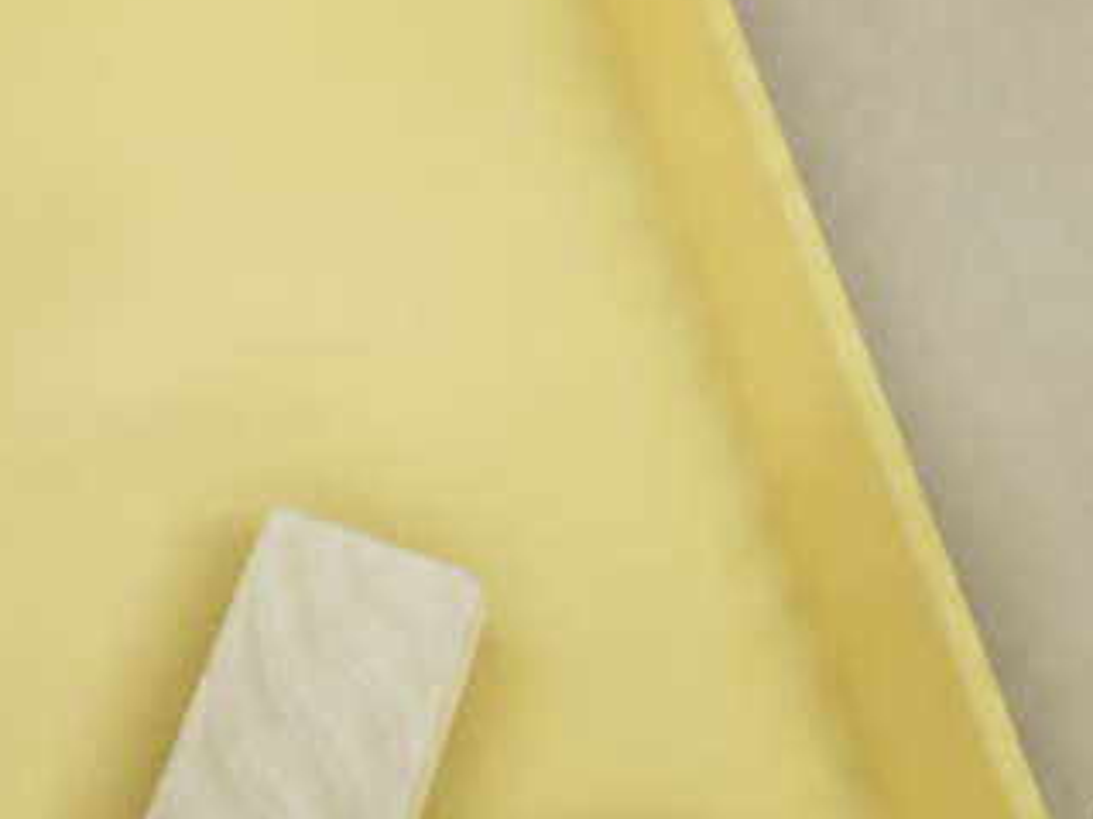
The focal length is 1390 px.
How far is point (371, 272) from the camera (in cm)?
13.1
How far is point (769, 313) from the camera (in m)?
0.12
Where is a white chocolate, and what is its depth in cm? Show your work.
Location: (323, 645)
Edges: (185, 718), (424, 805)
Size in the image = sqrt((424 - 185)^2 + (805 - 718)^2) = 254 px
Real size ≈ 1.9 cm
Depth = focal length * real size / size in the image = 1390 * 1.9 / 254 = 10.4 cm
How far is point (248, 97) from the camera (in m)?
0.14
